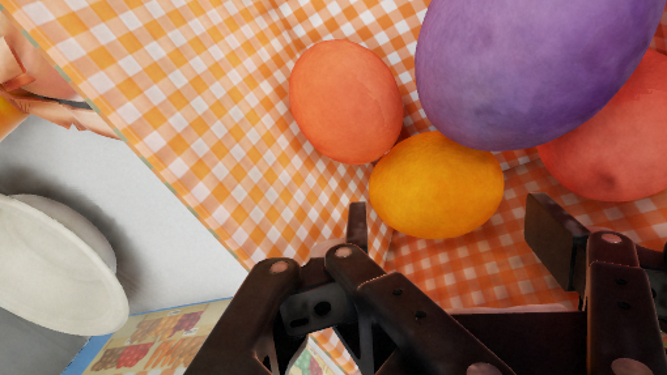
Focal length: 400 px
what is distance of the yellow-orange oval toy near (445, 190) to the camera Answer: 15.5 cm.
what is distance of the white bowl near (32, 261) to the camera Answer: 36.7 cm.
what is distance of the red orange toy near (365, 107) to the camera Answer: 14.7 cm.
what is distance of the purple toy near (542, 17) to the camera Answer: 9.6 cm.
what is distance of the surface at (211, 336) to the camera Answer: 9.1 cm.
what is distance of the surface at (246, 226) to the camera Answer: 14.8 cm.
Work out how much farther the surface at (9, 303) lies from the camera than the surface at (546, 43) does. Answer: 26.1 cm.
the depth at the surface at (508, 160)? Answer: 19.7 cm.
